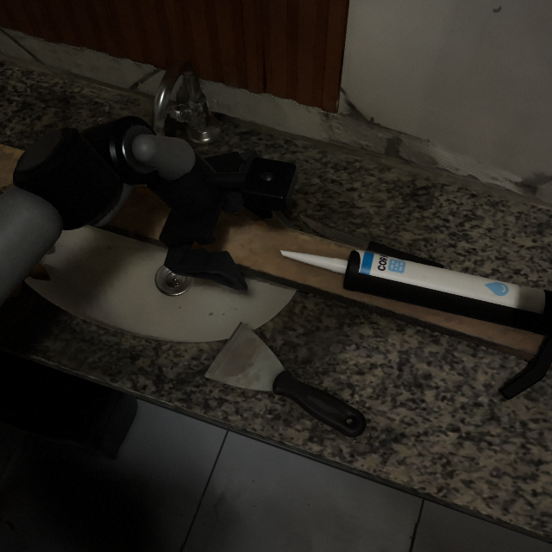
[request] the spot at (x=266, y=29) further than 2000mm from cam
[A] Yes [B] No
[reply] B
[request] Could you estimate how far the black handled putty knife at pixel (x=247, y=360) is from the camera?
[A] 414mm [B] 1482mm [C] 783mm
[reply] C
[request] Depth reading at the white sealant nozzle at pixel (x=332, y=262)?
[A] 479mm [B] 788mm [C] 177mm [D] 291mm
[reply] B
[request] Which is closest to the camera between the metal tap at pixel (x=210, y=125) and the tap spout at pixel (x=167, y=88)?
[A] the metal tap [B] the tap spout
[reply] B
